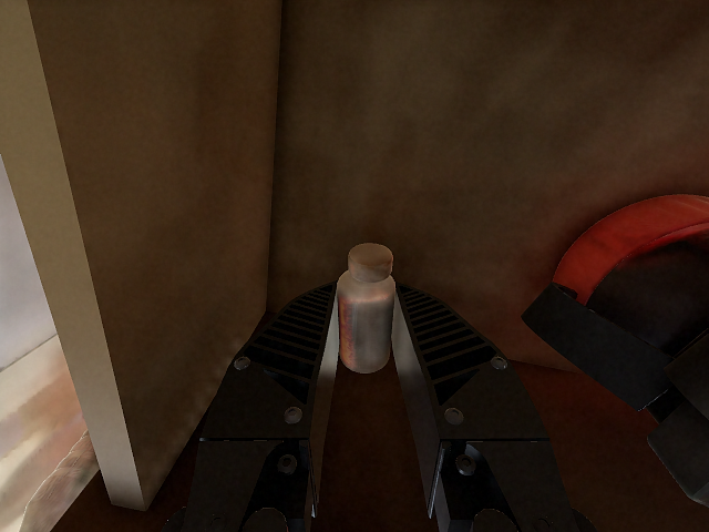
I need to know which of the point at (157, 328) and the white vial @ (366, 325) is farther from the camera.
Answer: The white vial @ (366, 325), by depth.
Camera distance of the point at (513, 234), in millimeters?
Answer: That's 149 mm.
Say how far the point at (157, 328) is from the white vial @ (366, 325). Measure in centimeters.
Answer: Best guess: 6.1 cm.
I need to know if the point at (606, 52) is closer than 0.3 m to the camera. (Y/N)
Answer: Y
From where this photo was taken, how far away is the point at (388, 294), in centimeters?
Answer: About 10.9 cm.
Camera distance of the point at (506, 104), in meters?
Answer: 0.126 m.
